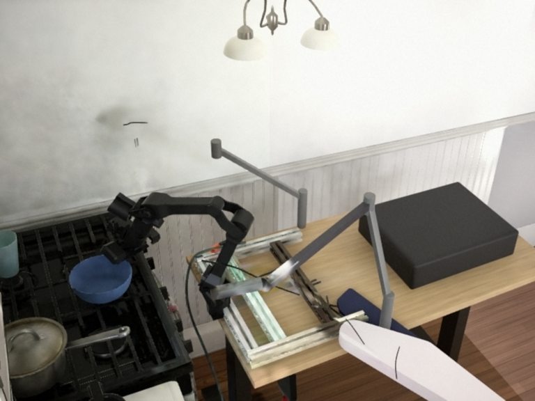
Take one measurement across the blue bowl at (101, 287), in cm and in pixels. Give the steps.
True span ≈ 17.3 cm
Opposite edges: (69, 279), (130, 279)
Span in the image = 130 − 69 = 61 px
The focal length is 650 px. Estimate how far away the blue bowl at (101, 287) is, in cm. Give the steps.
Depth = focal length × true span / span in the image = 650 × 17.3 / 61 = 184.3 cm
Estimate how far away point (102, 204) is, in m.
2.30
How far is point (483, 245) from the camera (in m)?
2.22
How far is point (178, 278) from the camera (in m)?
2.67
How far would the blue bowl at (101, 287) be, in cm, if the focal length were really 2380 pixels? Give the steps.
Depth = focal length × true span / span in the image = 2380 × 17.3 / 61 = 675.0 cm
